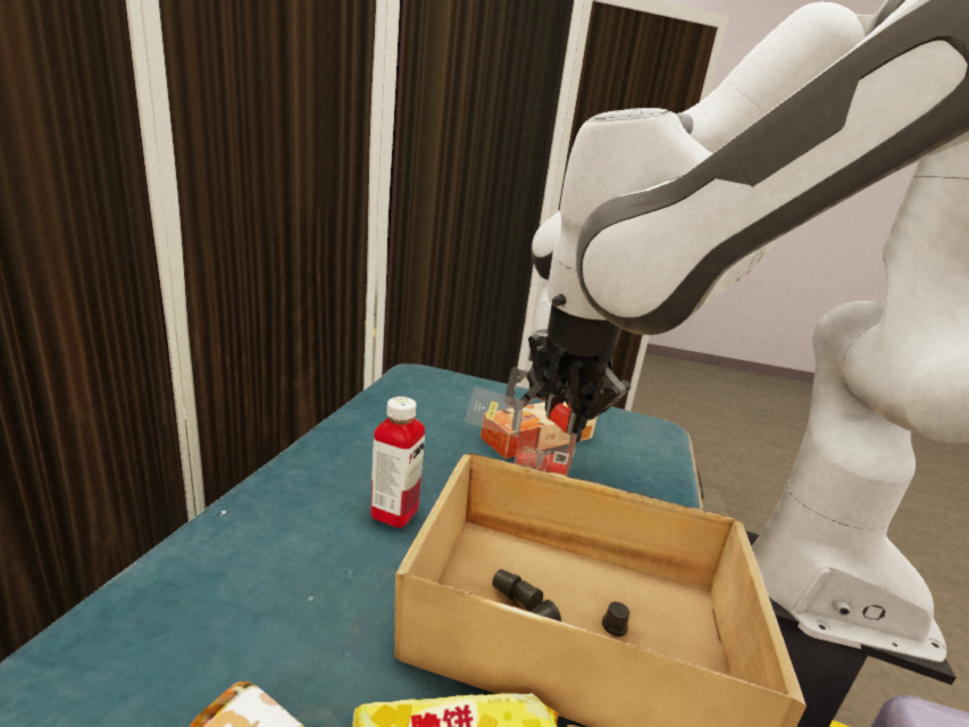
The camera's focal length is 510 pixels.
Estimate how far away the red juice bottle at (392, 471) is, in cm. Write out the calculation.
Real size ≈ 7.1 cm
Opposite edges: (372, 470), (421, 473)
Size in pixels = √((421 − 372)² + (473 − 470)²) = 49 px
Depth = focal length × real size / size in pixels = 510 × 7.1 / 49 = 73.9 cm
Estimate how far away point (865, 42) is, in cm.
23.6
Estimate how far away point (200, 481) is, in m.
1.218
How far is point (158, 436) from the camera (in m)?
1.074
